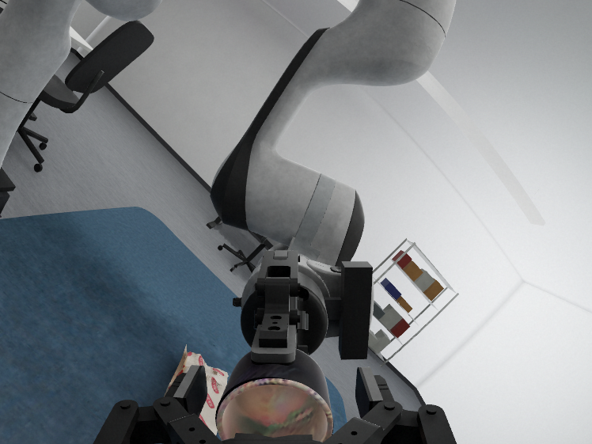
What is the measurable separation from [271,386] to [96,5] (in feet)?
1.52

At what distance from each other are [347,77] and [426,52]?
9.1 centimetres

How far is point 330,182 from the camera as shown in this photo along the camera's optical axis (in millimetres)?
396

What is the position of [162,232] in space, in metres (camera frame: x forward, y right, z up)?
(0.791, -0.312, -0.021)

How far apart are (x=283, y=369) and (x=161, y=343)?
1.208ft

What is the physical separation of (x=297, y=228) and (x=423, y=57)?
0.23 metres

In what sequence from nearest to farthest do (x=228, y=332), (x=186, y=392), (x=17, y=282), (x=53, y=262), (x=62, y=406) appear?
(x=186, y=392) → (x=62, y=406) → (x=17, y=282) → (x=53, y=262) → (x=228, y=332)

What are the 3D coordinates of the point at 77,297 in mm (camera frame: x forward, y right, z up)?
(385, -279, -91)

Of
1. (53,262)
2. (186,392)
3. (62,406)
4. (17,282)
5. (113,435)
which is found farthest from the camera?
(53,262)

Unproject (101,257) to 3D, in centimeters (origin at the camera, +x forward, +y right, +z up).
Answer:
(50.1, -30.7, -5.2)

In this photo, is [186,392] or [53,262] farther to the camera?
[53,262]

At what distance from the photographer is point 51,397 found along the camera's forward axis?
0.24 metres

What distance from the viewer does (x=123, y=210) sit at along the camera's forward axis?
70.1 centimetres

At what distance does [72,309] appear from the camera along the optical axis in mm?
361

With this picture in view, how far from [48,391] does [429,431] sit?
1.048 ft

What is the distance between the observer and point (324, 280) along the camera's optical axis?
0.34m

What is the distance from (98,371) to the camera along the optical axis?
0.32m

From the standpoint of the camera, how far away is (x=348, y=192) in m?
0.39

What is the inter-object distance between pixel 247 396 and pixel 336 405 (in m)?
0.68

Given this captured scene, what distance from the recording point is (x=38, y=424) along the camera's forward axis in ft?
0.68

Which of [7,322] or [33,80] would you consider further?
[33,80]

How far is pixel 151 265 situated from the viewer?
622 millimetres

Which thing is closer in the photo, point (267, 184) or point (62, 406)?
point (62, 406)
